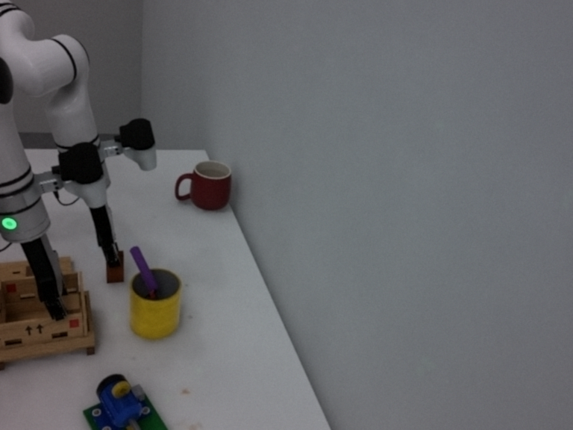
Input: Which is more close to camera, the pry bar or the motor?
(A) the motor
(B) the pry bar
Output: A
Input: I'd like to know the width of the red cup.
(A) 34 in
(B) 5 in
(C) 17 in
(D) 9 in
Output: B
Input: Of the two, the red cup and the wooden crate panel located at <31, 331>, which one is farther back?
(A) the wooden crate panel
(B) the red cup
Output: B
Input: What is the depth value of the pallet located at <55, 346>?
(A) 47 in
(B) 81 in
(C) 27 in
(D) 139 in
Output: C
